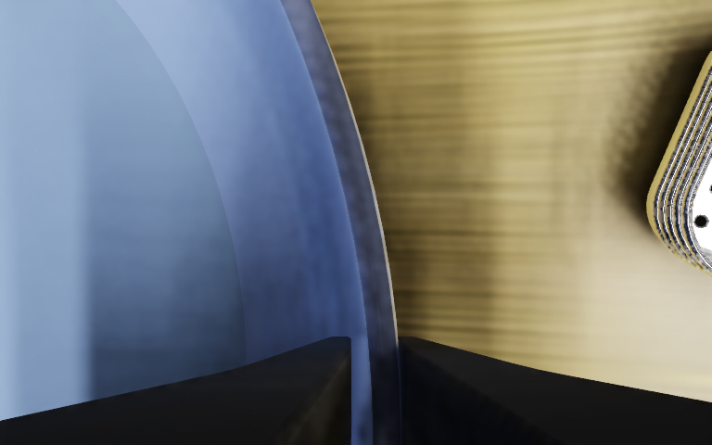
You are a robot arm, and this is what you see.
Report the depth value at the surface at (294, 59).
approximately 7.5cm

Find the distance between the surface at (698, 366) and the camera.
approximately 21.2cm

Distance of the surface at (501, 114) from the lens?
approximately 22.6cm

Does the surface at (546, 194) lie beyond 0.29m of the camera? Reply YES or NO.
NO

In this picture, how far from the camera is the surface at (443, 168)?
approximately 23.3cm

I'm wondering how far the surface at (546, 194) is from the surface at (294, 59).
approximately 16.7cm

